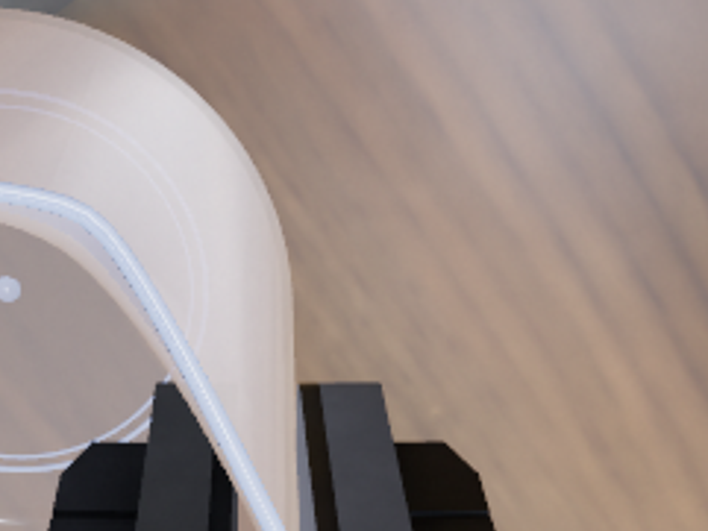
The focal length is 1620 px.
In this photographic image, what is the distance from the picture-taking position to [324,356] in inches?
12.01

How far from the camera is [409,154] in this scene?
0.956 feet

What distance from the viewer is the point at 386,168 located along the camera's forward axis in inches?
11.49

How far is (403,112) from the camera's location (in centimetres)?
28.8

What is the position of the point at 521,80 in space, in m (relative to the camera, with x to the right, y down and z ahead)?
(0.029, -0.032, 0.288)

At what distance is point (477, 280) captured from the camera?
302mm

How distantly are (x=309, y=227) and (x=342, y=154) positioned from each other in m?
0.015

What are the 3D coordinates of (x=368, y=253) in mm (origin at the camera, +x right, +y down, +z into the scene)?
(3, -2, 298)

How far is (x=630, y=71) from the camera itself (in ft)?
0.949

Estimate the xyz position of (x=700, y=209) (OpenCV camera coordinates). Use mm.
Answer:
(63, -10, 301)

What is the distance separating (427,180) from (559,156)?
24mm

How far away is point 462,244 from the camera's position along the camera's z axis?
299 mm

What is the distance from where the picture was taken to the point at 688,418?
317mm

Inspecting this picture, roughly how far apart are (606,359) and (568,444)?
19 millimetres

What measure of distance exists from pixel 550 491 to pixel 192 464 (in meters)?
0.211

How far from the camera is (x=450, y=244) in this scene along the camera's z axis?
29.9 centimetres
